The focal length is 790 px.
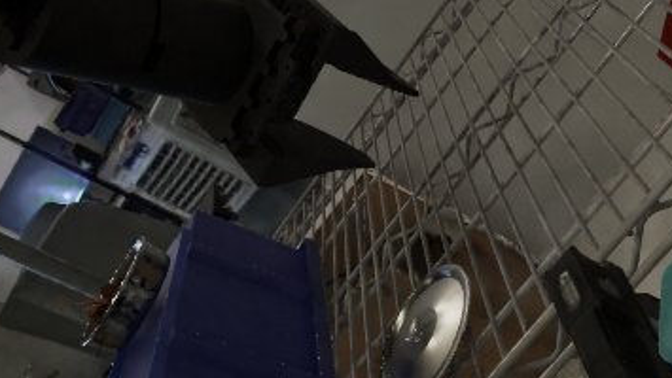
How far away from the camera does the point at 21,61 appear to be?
354 millimetres

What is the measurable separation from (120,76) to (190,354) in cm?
25.4

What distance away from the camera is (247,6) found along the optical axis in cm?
41.8

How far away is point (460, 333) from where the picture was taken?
0.471 meters

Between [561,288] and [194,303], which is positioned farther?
[194,303]

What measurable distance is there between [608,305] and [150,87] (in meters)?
0.245

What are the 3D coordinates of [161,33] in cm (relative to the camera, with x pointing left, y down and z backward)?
(7.9, -7.2, -37.5)

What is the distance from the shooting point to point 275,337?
0.643m

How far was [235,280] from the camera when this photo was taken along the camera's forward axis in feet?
2.276

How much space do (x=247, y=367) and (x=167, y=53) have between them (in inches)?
10.95

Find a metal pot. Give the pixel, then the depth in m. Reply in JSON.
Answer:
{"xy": [131, 305], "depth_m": 0.652}

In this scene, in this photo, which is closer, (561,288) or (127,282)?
(561,288)

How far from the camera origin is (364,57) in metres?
0.417

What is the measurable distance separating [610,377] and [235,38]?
0.255 meters

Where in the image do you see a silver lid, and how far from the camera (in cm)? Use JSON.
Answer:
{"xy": [413, 352], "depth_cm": 51.1}

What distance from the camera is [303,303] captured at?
0.715 meters

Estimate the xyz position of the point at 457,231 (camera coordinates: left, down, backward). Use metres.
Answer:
(-0.228, 0.080, -1.476)

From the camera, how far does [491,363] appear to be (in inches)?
56.69
